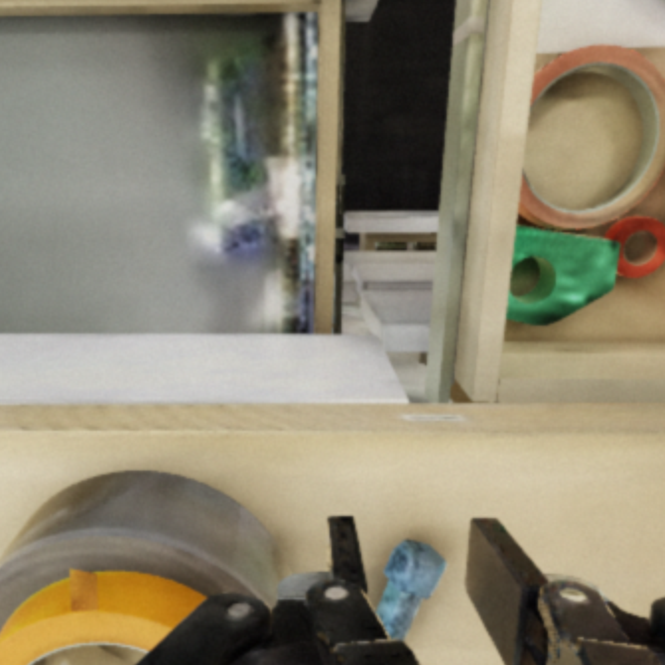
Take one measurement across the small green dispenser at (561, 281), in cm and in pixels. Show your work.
Physical size ≈ 5.0 cm
Endpoints: (555, 323), (569, 232)
Size in the image = √((569 - 555)² + (323 - 232)²) = 92 px
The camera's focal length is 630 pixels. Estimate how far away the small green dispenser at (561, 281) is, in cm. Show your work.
Distance from the camera = focal length · physical size / size in the image = 630 · 5.0 / 92 = 34.2 cm
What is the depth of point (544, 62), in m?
0.34
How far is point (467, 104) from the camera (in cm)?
30.6
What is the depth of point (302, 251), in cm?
45.9
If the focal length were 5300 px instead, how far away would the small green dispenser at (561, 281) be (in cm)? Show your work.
Distance from the camera = focal length · physical size / size in the image = 5300 · 5.0 / 92 = 288.0 cm
